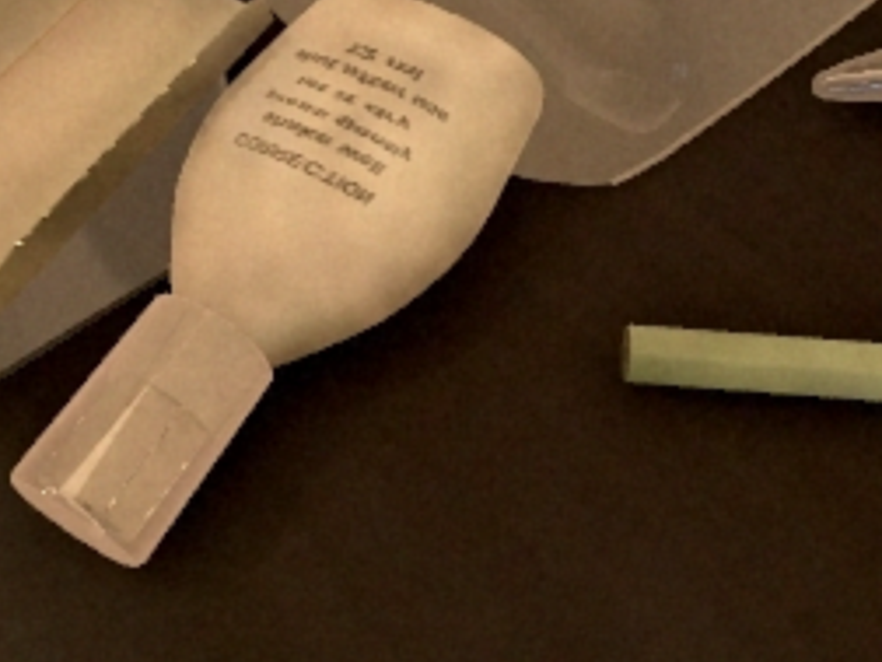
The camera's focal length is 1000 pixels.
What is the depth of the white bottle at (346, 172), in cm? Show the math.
True size ≈ 3.6 cm
Opposite edges: (231, 86), (458, 256)
Size in pixels = √((458 - 231)² + (256 - 86)²) = 284 px
Depth = focal length × true size / size in pixels = 1000 × 3.6 / 284 = 12.7 cm
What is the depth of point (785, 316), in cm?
13.0
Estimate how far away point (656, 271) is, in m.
0.13
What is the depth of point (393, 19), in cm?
13.1
